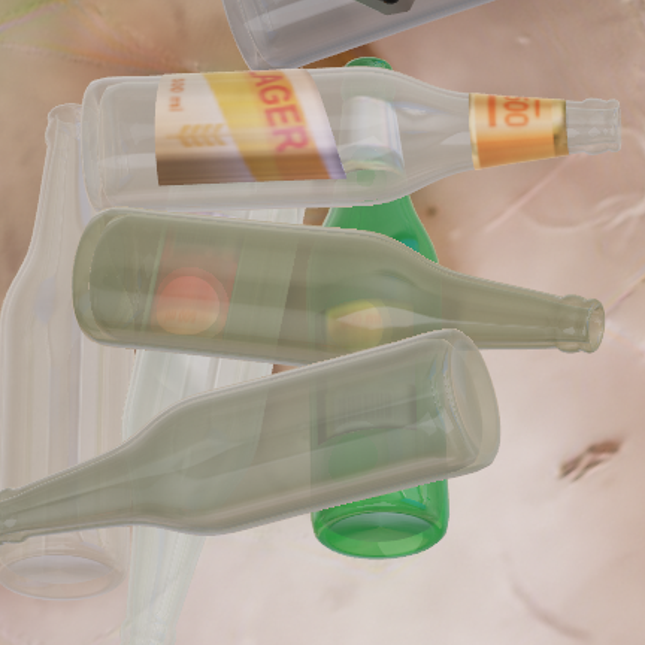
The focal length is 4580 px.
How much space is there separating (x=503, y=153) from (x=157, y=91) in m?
0.180

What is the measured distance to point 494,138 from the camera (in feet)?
7.660

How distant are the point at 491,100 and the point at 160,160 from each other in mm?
172

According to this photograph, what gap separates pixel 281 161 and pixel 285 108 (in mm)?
27

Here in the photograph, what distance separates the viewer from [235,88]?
2345 millimetres

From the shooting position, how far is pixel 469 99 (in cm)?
234.2

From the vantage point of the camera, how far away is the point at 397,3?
7.637 feet

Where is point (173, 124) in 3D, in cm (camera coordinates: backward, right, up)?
(-234.0, -7.6, 10.1)

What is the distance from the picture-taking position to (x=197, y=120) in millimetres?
2339

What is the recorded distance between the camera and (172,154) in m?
2.340

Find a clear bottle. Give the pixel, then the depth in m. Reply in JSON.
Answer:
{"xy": [194, 132], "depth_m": 2.338}

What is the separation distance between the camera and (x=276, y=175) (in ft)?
7.668

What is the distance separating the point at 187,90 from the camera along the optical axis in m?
2.349

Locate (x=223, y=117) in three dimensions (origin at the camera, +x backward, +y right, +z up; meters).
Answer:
(-2.337, -0.051, 0.105)
